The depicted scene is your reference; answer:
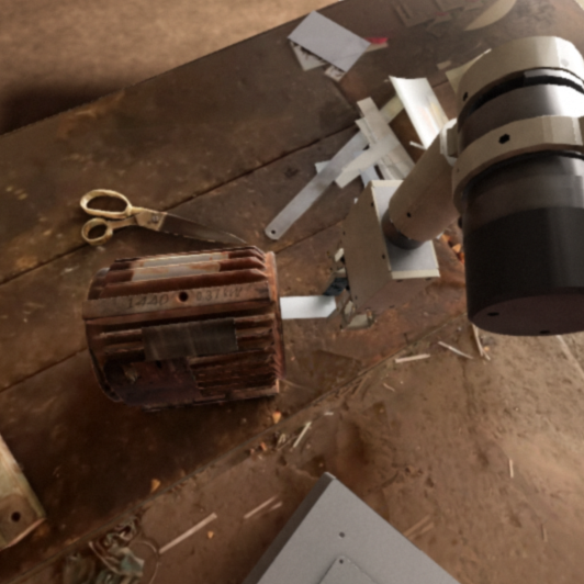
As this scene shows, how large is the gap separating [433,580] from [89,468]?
85.3cm

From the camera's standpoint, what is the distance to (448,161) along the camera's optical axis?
0.236m

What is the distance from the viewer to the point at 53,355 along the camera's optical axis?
55.1cm

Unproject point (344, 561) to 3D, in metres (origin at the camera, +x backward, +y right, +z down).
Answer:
(-0.988, 0.117, 0.602)

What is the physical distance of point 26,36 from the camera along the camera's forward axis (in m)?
1.821

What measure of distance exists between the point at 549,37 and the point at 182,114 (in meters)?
0.572

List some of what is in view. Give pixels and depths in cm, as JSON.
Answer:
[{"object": "scissors", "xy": [169, 220], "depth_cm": 60.2}, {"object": "steel ruler", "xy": [352, 145], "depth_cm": 65.4}, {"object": "off-white strip", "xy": [373, 112], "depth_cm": 67.0}, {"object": "brown motor housing", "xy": [178, 341], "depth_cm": 40.0}]

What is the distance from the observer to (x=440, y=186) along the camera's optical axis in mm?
249

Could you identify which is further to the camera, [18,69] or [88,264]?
[18,69]

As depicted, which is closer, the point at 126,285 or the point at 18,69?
the point at 126,285

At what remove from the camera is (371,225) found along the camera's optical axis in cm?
33.8

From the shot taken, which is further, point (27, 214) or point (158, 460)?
point (27, 214)

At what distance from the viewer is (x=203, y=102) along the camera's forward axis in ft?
2.213

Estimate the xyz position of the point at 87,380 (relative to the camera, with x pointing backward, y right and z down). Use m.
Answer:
(-0.542, -0.242, 0.105)

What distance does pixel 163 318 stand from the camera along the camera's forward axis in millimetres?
417

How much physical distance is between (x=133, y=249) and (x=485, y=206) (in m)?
0.510

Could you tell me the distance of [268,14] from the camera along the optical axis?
1.933 meters

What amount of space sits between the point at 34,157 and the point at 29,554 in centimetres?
49.5
